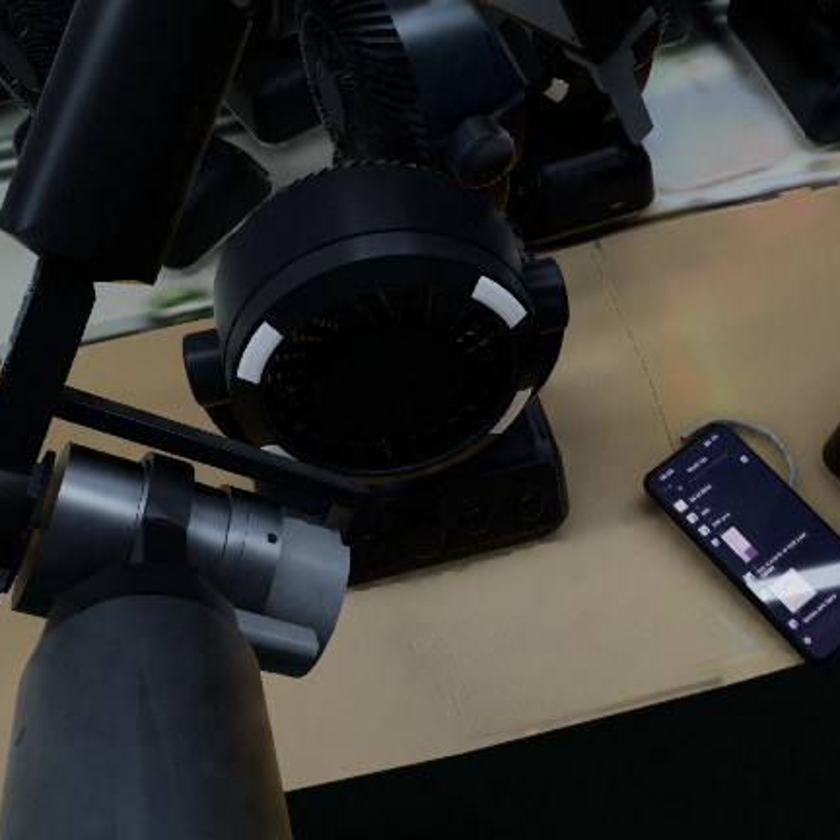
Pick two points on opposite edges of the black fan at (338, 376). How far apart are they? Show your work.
Physical size ≈ 21.2 cm
Edge pixels: (205, 410), (569, 319)
Apparent size = √((569 - 205)² + (410 - 319)²) = 375 px
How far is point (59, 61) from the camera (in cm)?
35.5
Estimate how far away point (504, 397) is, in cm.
64.9
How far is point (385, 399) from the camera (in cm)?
62.7
